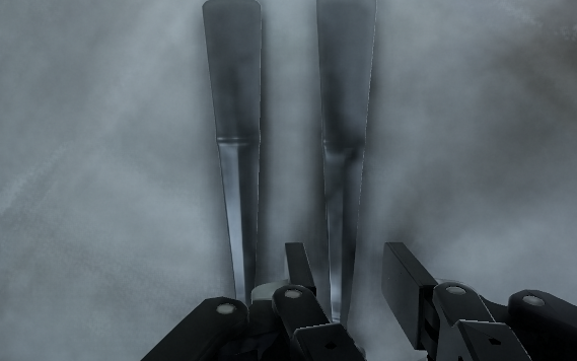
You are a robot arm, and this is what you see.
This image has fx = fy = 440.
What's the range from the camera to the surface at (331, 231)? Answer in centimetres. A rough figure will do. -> approx. 17 cm
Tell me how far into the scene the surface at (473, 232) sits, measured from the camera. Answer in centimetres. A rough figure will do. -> approx. 18 cm
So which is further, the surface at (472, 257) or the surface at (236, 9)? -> the surface at (472, 257)
